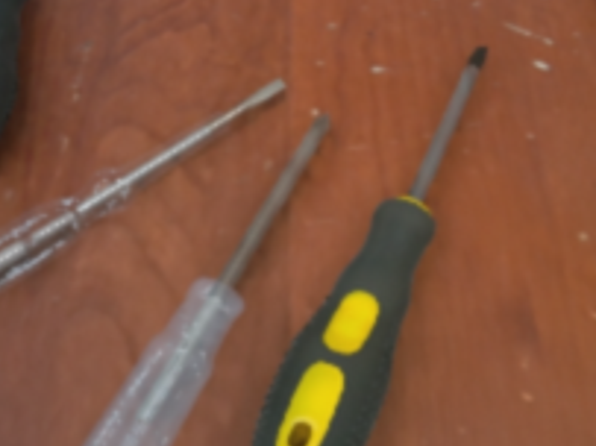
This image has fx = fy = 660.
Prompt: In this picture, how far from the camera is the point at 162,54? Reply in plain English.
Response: 236mm, roughly.

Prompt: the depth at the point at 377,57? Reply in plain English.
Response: 228mm.

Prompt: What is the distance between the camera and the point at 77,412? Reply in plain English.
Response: The point at 77,412 sits about 176mm away.

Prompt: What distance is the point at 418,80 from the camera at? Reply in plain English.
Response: Roughly 221mm.

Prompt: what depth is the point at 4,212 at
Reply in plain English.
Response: About 209mm.

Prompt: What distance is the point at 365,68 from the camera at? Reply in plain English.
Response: 226mm.

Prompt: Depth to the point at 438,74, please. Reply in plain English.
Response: It's roughly 222mm from the lens.

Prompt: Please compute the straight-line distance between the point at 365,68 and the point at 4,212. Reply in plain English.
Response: It comes to 121mm.

